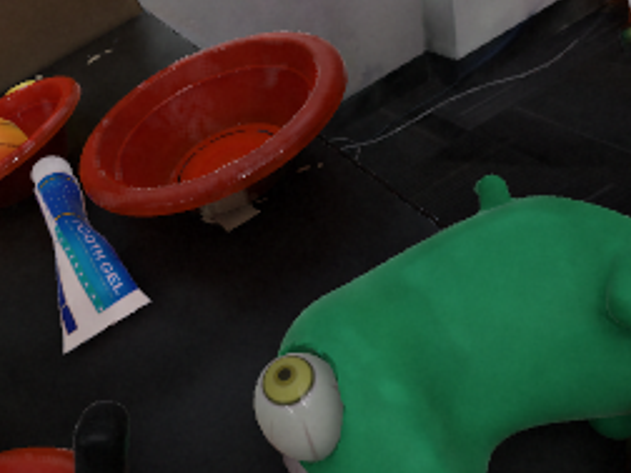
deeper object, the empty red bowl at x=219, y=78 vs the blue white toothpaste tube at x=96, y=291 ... empty red bowl
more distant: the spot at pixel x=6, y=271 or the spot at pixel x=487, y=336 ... spot at pixel x=6, y=271
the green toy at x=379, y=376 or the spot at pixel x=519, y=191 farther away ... spot at pixel x=519, y=191
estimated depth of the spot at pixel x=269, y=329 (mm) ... 216
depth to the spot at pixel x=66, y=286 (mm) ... 236
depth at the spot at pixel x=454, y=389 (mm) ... 138
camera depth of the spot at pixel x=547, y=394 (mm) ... 141
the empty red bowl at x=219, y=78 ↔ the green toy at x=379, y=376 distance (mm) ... 268
